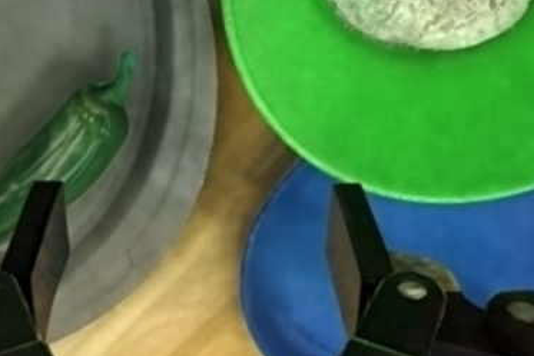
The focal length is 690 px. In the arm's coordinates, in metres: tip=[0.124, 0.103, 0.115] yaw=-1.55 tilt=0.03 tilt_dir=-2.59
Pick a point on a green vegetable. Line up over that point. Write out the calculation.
Green vegetable: pixel (52, 150)
Where the gripper would land: (195, 49)
Offset right in the picture ≈ -0.055 m
Offset up in the picture ≈ -0.032 m
Picture right, in the arm's axes = (cos(yaw), sin(yaw)) = (cos(-1.55), sin(-1.55)) = (0.021, -1.000)
Picture up, in the arm's axes = (-sin(yaw), cos(yaw)) = (1.000, 0.021)
Move = offset right × picture right + offset up × picture up = -0.055 × (0.021, -1.000) + (-0.032) × (1.000, 0.021) = (-0.033, 0.054) m
Goal = tip + move = (0.124, 0.103) + (-0.033, 0.054) = (0.091, 0.157) m
Length of the move = √((-0.033)² + 0.054²) = 0.063 m
Lined up to begin with (within 0.02 m)? 0.063 ≥ 0.02, so no
